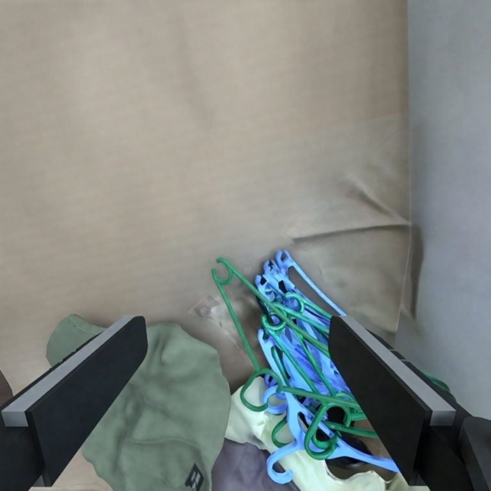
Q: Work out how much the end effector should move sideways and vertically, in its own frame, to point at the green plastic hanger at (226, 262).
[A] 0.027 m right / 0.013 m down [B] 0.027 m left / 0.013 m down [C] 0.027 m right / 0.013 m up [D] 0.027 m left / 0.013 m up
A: [B] 0.027 m left / 0.013 m down
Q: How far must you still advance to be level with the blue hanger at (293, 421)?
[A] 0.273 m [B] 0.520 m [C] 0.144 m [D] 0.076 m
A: [C] 0.144 m
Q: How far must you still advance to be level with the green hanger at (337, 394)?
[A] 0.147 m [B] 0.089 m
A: [A] 0.147 m
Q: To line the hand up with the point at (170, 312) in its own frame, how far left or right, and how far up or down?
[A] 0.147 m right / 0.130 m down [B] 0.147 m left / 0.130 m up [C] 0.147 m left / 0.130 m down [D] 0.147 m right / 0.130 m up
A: [C] 0.147 m left / 0.130 m down
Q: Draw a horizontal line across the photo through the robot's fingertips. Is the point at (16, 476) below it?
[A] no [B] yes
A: [B] yes
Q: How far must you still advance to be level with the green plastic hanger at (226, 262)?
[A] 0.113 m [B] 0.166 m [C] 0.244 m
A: [B] 0.166 m
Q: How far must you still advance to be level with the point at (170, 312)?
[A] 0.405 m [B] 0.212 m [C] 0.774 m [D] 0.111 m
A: [B] 0.212 m
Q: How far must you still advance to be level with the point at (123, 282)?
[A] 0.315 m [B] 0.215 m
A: [B] 0.215 m
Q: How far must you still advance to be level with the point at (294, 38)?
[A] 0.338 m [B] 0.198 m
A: [B] 0.198 m
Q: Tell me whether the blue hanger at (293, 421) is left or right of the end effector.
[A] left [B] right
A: [B] right
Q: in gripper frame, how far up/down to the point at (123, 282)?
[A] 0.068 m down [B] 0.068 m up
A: [A] 0.068 m down
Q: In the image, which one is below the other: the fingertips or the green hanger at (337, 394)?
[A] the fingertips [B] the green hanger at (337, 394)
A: [B] the green hanger at (337, 394)
